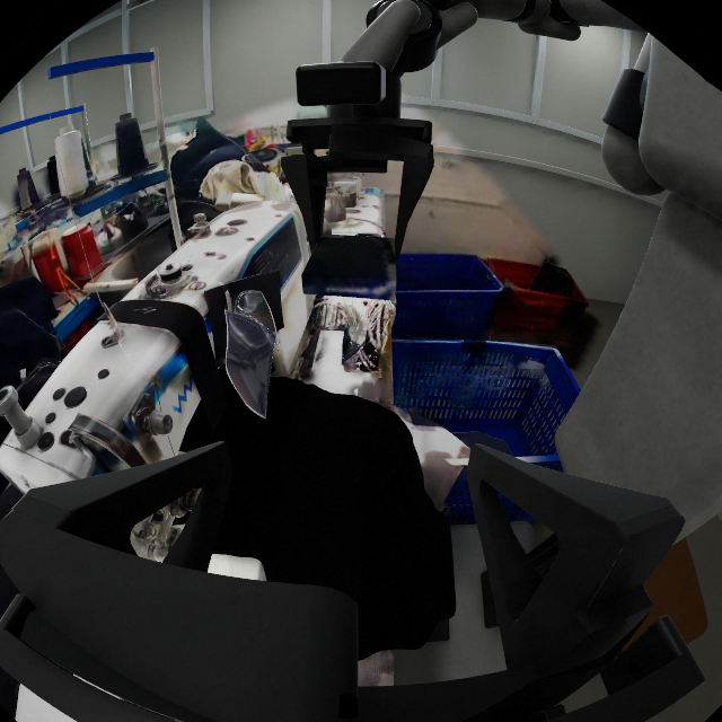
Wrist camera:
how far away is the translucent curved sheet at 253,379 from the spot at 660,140 342 mm
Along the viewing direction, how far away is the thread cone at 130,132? 414 mm
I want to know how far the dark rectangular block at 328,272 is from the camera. 207 mm
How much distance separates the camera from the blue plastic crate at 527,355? 1084 mm
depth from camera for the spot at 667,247 158 mm
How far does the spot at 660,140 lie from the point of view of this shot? 118 mm
